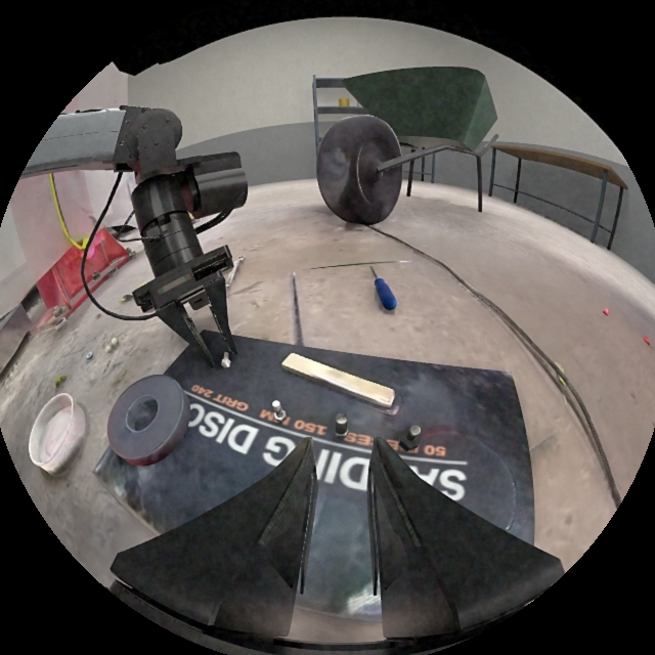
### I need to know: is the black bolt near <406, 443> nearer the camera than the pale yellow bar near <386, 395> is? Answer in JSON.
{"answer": true}

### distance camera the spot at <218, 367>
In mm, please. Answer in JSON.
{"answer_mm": 224}

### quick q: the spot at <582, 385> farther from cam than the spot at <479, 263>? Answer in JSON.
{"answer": false}

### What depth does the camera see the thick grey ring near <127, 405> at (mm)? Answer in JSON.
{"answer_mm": 164}

